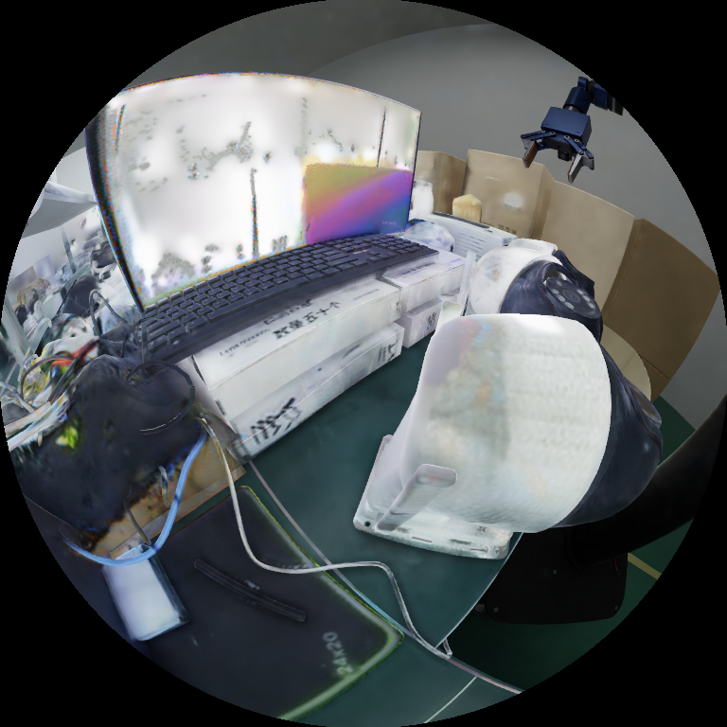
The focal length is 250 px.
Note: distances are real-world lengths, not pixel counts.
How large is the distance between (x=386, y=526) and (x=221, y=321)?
0.22 metres

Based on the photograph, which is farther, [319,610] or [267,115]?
[267,115]

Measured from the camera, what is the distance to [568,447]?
6.1cm

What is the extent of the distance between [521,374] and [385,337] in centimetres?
23.5

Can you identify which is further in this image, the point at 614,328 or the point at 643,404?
the point at 614,328

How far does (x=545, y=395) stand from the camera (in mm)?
67

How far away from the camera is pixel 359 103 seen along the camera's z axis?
0.25 meters

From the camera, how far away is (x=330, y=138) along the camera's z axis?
27.2 centimetres

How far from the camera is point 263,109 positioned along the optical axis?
183mm

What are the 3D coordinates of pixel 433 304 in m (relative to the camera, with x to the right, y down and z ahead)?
(0.104, -0.089, 0.361)

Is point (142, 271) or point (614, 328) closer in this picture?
point (142, 271)

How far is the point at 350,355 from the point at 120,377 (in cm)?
23.1

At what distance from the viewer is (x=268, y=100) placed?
0.18 metres

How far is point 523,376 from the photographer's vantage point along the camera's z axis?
7.2cm

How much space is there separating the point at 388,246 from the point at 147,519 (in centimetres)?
48.8

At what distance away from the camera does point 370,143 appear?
317 millimetres

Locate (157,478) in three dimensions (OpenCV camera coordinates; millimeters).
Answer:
(-174, 97, 147)
